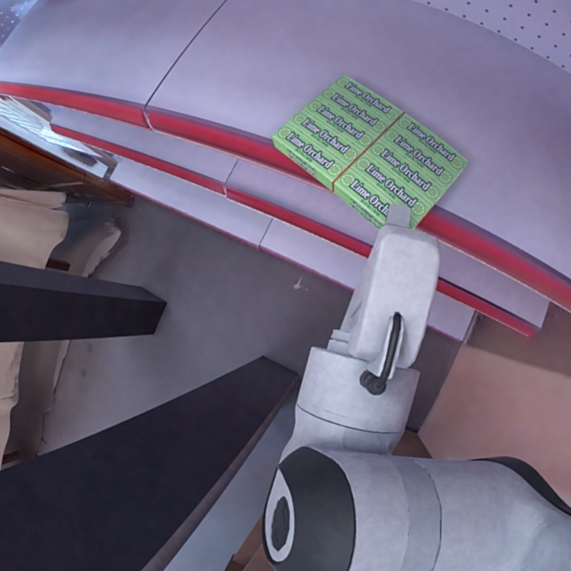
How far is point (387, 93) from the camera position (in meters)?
0.300

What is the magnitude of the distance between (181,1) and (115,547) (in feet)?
2.198

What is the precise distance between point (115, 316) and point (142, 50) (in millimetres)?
790

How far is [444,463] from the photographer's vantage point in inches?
6.30

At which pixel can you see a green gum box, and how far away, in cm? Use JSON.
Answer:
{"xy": [352, 161], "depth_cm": 27.0}

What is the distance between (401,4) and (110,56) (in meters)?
0.424

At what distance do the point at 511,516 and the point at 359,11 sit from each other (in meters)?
0.511

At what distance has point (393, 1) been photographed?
0.309 m

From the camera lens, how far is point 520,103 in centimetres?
27.3

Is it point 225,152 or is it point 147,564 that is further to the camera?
point 225,152

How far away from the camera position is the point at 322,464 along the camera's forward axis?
15.8cm

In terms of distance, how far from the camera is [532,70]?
27.2 cm

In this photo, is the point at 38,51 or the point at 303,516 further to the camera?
the point at 38,51

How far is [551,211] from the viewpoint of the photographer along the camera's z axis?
26.1 centimetres

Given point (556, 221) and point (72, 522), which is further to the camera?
point (556, 221)

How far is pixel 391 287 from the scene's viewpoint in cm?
16.3

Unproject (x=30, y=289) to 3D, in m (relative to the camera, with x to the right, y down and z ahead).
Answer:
(-0.558, 0.014, 0.585)

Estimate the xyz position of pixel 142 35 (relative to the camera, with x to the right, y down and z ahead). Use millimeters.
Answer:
(-216, -371, 367)
